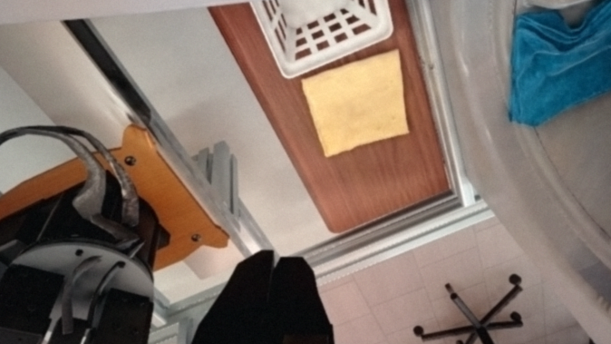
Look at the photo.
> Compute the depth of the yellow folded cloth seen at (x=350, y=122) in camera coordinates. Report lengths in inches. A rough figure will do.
18 in.
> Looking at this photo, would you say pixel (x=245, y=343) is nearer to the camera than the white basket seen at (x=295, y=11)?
Yes.
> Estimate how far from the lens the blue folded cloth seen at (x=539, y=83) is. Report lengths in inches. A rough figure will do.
13 in.
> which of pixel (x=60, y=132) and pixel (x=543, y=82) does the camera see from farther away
Pixel (x=543, y=82).
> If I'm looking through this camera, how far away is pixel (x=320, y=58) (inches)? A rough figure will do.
14 in.
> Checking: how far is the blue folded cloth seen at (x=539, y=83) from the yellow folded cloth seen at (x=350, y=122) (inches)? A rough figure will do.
7 in.
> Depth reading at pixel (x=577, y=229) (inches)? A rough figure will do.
13 in.
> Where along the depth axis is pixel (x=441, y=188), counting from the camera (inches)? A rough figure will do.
21 in.
